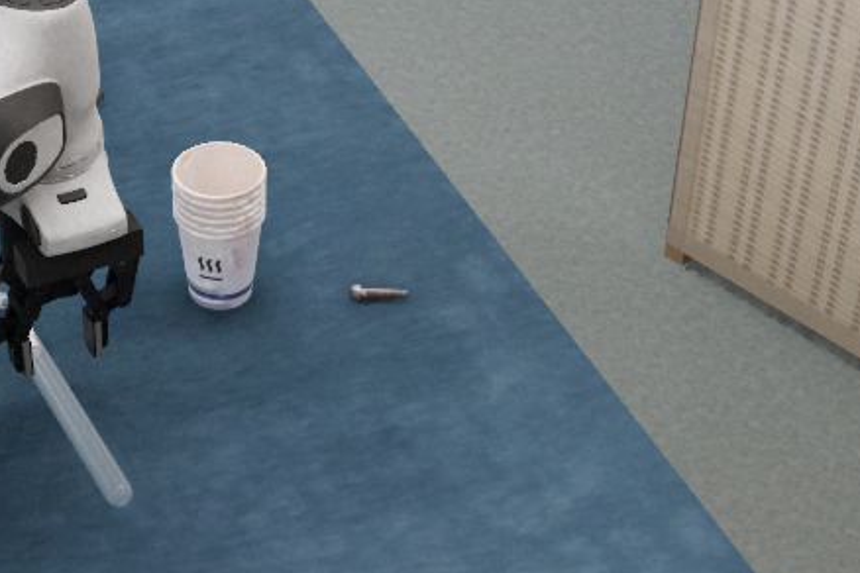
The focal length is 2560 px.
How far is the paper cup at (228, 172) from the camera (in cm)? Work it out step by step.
Actual size ≈ 7.3 cm
Edges: (173, 172), (264, 172)
Size in the image = 264 - 173 = 91 px
Depth = focal length * actual size / size in the image = 2560 * 7.3 / 91 = 205.4 cm
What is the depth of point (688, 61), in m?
3.709
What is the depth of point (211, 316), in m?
2.089
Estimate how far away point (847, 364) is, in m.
3.195
